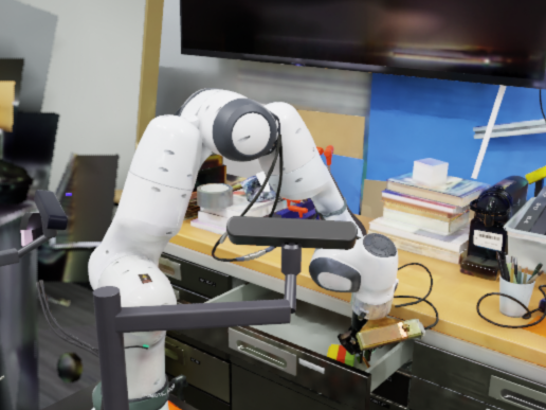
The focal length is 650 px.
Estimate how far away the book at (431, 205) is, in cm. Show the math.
True size: about 23.8 cm
Edge pixels: (382, 197), (465, 212)
Size in pixels = sqrt((465 - 382)^2 + (212 - 197)^2) = 84 px
Depth = focal length * true size / size in pixels = 650 * 23.8 / 84 = 184.2 cm
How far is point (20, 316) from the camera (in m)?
2.302
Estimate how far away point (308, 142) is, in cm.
118.4
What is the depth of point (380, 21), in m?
2.047
